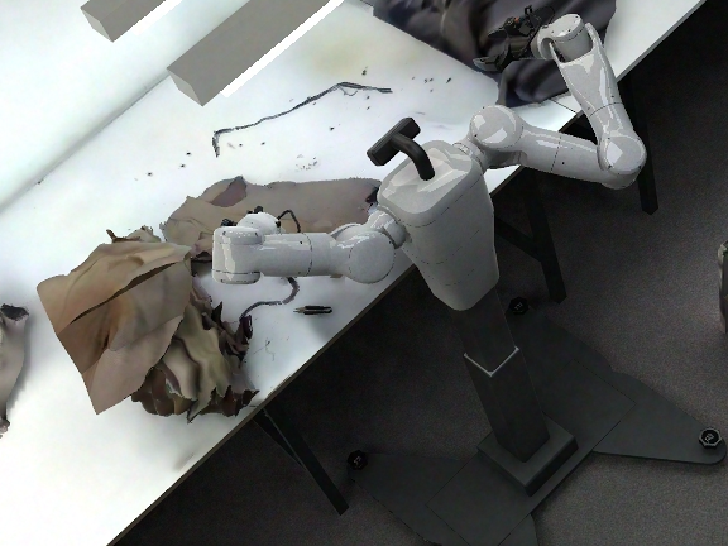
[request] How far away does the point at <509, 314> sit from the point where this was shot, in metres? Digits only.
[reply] 3.75
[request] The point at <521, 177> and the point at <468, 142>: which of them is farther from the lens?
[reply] point at <521, 177>
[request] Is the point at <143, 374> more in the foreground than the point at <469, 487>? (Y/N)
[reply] Y
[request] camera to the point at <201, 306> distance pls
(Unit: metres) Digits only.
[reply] 2.82
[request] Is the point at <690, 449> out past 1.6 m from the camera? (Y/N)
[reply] Y
